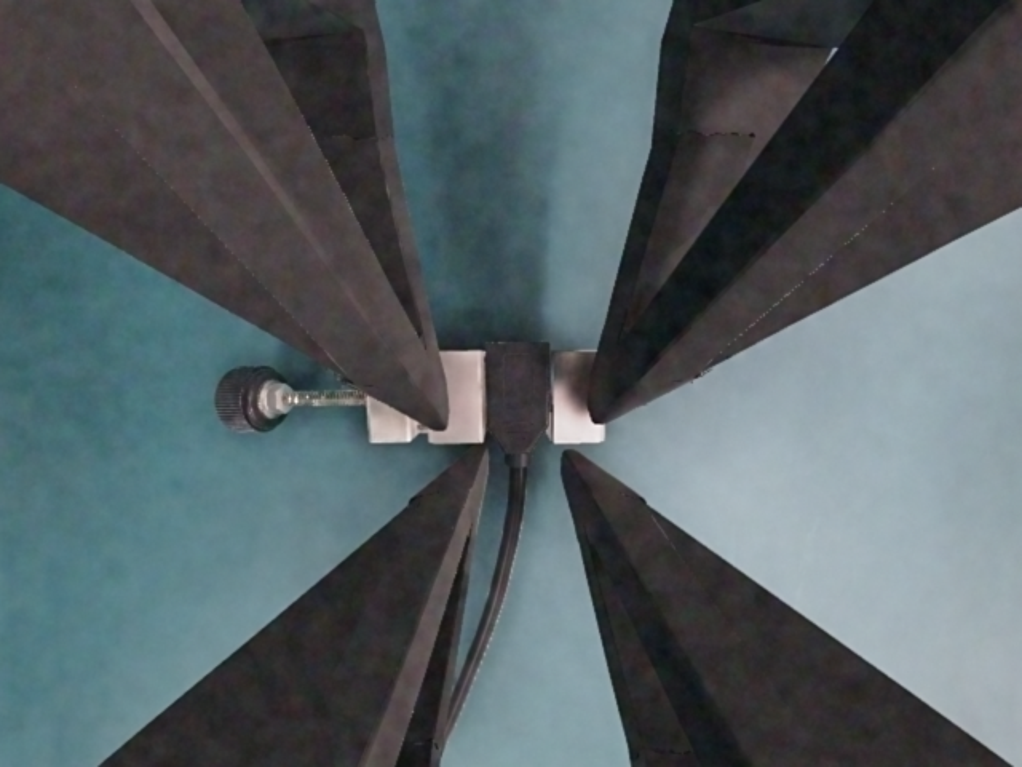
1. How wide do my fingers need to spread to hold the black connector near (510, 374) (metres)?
0.018 metres.
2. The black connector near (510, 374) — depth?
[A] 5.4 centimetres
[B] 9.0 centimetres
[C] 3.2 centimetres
[B]
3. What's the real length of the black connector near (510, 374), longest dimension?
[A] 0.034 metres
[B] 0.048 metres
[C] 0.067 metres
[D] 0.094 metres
[A]
